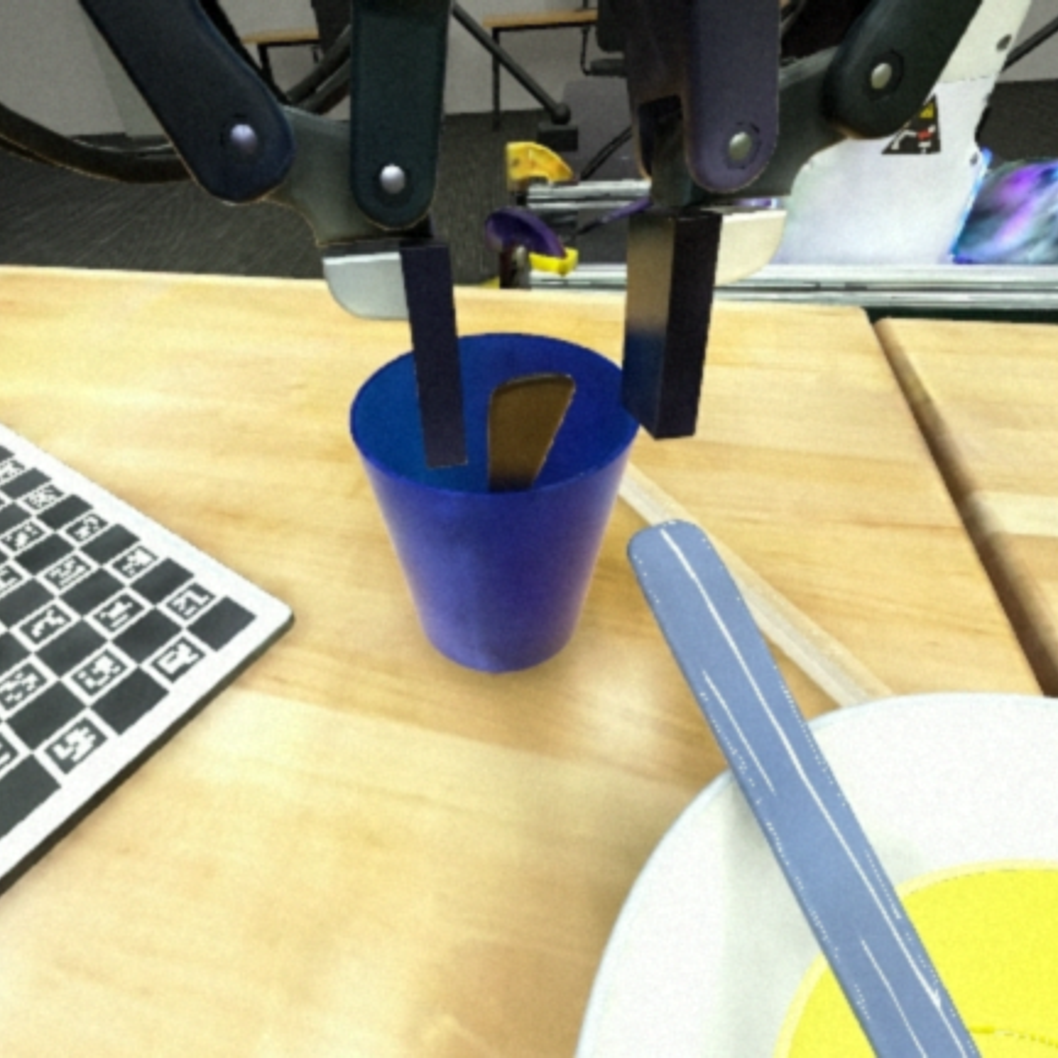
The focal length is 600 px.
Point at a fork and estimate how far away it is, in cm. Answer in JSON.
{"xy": [799, 819], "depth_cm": 10.2}
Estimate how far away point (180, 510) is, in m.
0.292
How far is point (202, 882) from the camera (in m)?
0.172
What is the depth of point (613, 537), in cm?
26.2
